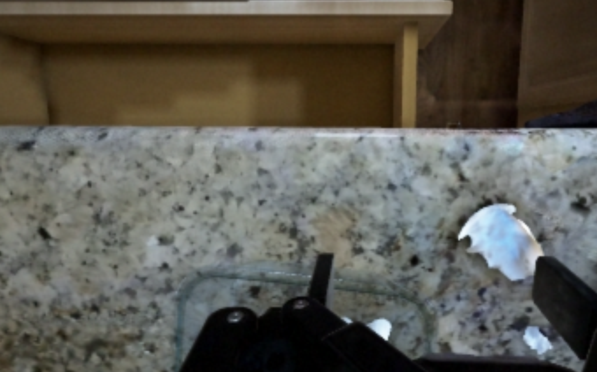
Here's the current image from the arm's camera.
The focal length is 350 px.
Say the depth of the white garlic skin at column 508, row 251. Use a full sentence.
Measured from the camera, the white garlic skin at column 508, row 251 is 24.3 cm away.
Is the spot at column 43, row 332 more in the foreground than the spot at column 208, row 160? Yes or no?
no
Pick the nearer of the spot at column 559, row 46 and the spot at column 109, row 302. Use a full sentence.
Of the two, the spot at column 559, row 46 and the spot at column 109, row 302, the one nearest the camera is the spot at column 109, row 302.
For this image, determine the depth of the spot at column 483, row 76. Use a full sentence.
In this image, the depth of the spot at column 483, row 76 is roughly 103.4 cm.
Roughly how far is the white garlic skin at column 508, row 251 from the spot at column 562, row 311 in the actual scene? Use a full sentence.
In the real scene, the white garlic skin at column 508, row 251 and the spot at column 562, row 311 are separated by 14.2 cm, point to point.
